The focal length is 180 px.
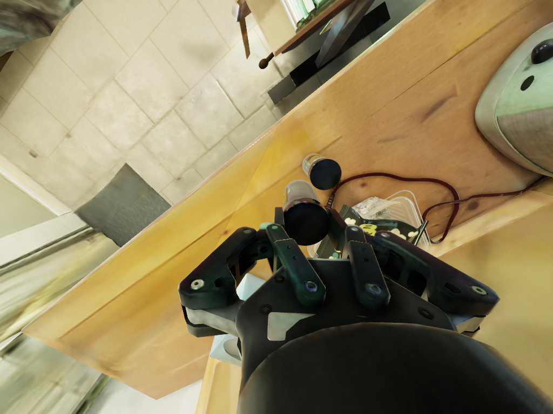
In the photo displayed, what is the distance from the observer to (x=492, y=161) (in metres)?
0.334

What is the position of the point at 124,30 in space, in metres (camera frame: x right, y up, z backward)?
(-0.818, 0.949, -0.958)

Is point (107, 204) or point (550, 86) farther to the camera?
point (107, 204)

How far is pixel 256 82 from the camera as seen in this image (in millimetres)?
1037

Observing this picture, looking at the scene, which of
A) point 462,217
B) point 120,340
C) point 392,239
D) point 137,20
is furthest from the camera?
point 137,20

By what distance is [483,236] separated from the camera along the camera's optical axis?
34.1 cm

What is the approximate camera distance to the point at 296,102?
42.21 inches

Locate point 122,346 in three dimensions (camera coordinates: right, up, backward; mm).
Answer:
(-470, -427, -543)

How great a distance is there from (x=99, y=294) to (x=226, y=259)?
600 mm

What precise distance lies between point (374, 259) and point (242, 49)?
1.286 meters

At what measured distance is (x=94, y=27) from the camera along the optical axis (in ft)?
3.132

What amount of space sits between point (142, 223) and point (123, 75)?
0.982 meters

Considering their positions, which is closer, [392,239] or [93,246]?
[392,239]

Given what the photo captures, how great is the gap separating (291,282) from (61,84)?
5.841ft

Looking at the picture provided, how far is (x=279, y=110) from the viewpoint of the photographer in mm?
1090

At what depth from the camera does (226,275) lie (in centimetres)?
8.1

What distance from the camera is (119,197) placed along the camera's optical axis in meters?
1.313

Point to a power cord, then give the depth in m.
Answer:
[453, 215], 0.365 m
